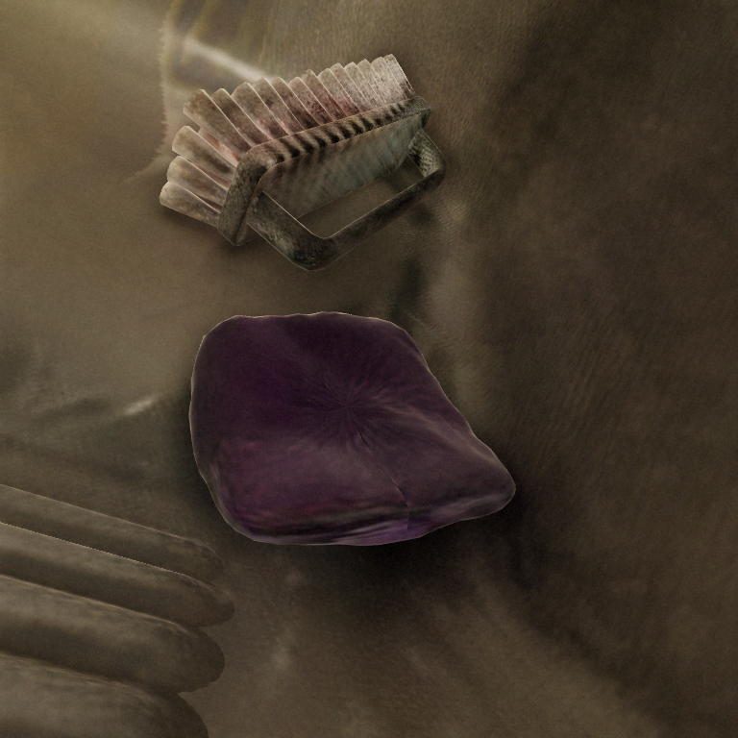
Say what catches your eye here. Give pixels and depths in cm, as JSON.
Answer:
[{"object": "purple sponge", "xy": [278, 391], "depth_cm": 13.8}, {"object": "scrub brush", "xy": [334, 123], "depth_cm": 21.3}]

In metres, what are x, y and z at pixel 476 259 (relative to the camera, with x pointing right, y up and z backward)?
(0.041, 0.042, -0.220)

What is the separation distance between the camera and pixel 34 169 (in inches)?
7.80

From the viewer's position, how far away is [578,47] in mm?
205

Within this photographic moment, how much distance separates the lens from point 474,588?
0.123 m

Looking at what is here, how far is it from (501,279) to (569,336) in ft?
0.202

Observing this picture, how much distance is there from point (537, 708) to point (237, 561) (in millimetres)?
60

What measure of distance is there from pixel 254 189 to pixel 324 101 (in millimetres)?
63

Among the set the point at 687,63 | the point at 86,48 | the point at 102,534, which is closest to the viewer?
the point at 102,534

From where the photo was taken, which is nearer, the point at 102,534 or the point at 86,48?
the point at 102,534

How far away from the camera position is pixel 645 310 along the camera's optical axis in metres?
0.111

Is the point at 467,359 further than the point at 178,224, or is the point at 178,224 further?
the point at 178,224

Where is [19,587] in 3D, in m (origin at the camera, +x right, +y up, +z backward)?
(-0.046, -0.029, -0.075)

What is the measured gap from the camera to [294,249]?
0.625 feet

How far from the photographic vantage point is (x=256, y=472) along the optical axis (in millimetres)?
116

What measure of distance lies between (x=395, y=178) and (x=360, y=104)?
52 millimetres

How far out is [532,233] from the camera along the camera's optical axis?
0.181 meters

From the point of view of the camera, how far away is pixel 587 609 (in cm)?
9.5
